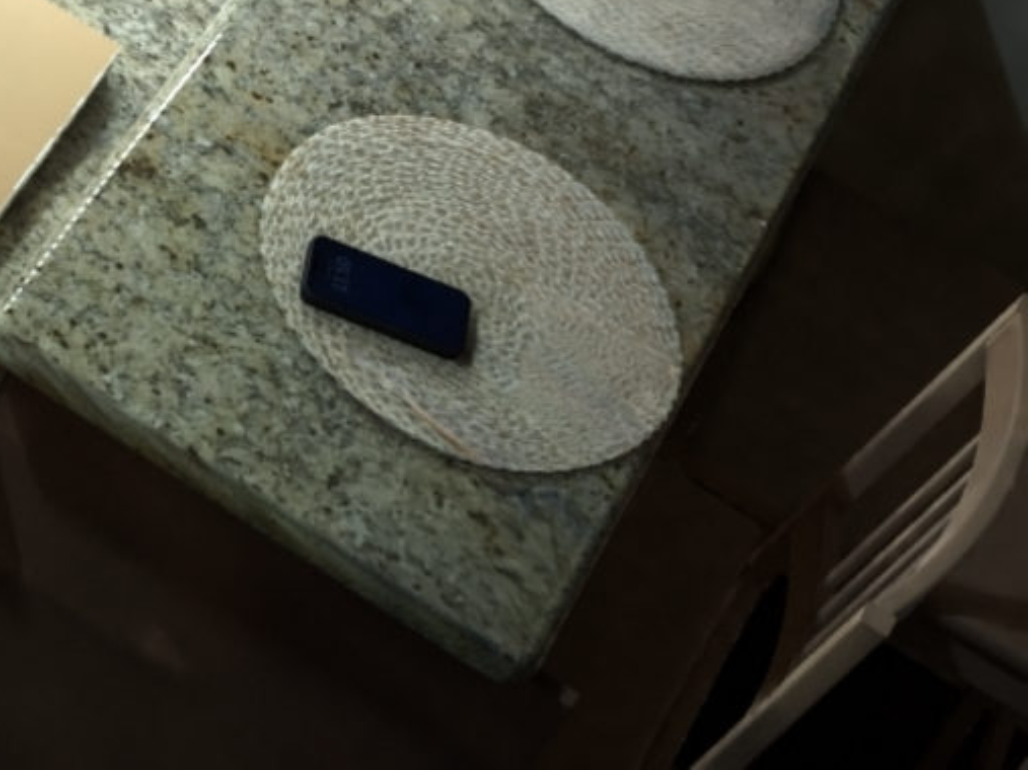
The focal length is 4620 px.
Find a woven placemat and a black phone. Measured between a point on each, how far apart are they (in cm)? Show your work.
Woven placemat: pixel (613, 357), depth ≈ 382.8 cm
Black phone: pixel (398, 292), depth ≈ 375.9 cm
Difference in the image plane ≈ 18.8 cm
Depth difference = 382.8 - 375.9 = 6.9 cm
Total distance = √(difference in the image plane² + depth difference²) = √(18.8² + 6.9²) = 20.0 cm
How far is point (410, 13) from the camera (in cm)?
402.3
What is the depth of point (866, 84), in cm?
461.1
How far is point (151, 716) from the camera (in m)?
3.800
